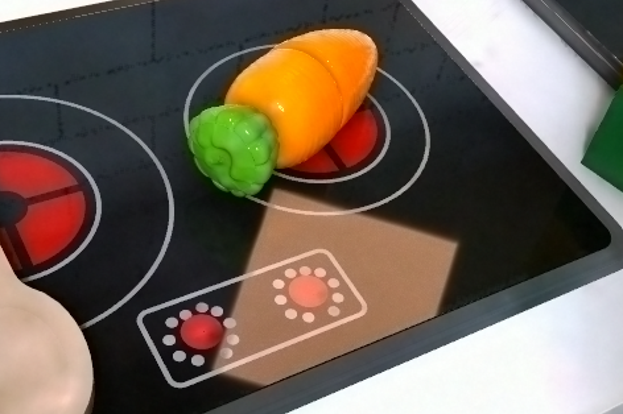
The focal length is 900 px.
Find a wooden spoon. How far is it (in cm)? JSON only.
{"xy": [24, 385], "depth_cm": 24.0}
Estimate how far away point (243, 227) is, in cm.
29.3
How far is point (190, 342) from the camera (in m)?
0.263
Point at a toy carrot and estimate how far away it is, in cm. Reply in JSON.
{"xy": [331, 49], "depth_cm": 30.3}
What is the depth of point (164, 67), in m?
0.337
